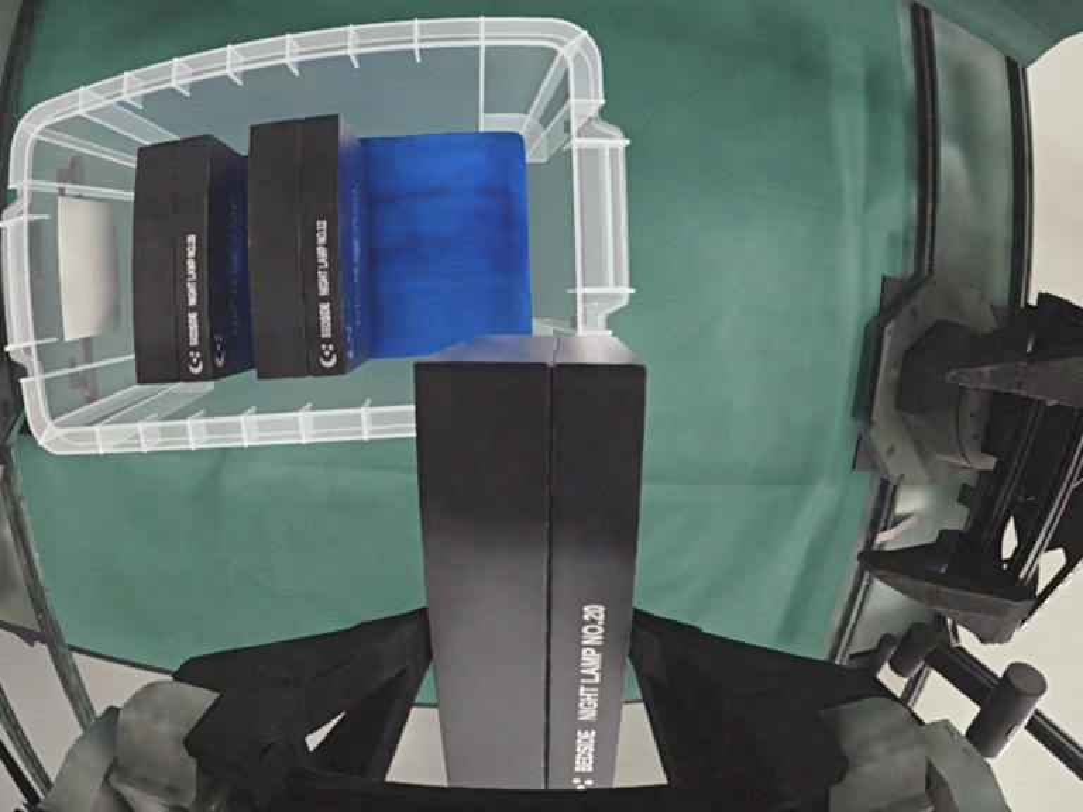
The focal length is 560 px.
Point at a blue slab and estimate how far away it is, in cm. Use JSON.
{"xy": [439, 277], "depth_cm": 36.5}
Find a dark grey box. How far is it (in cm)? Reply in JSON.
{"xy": [270, 251], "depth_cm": 26.4}
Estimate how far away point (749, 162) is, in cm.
39.9
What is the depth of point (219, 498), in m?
0.402
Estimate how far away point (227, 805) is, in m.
0.060
